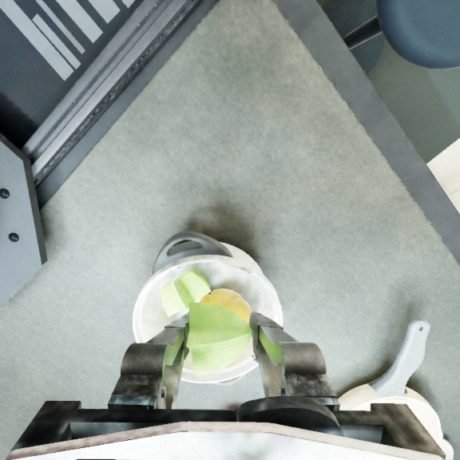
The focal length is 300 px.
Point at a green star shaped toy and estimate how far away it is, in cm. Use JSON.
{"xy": [172, 296], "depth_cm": 25.7}
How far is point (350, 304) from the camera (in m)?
0.297
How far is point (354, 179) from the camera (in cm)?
25.4
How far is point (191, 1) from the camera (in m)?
0.206
